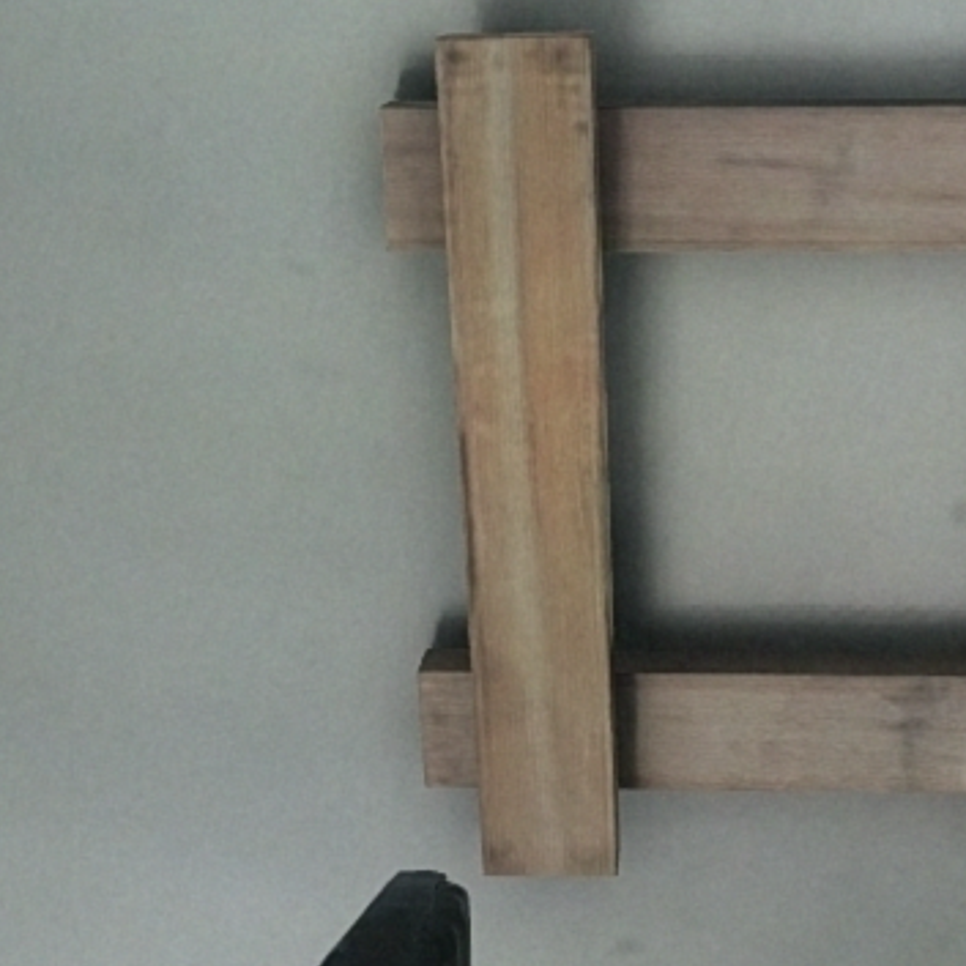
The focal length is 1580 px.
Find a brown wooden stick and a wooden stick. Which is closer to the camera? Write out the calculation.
Brown wooden stick: at (515, 244), depth ~ 18.6 cm
Wooden stick: at (767, 721), depth ~ 21.1 cm
Depths: 18.6 < 21.1
Closer: brown wooden stick
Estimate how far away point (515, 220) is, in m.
0.18
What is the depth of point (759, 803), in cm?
22.2
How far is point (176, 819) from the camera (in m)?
0.23
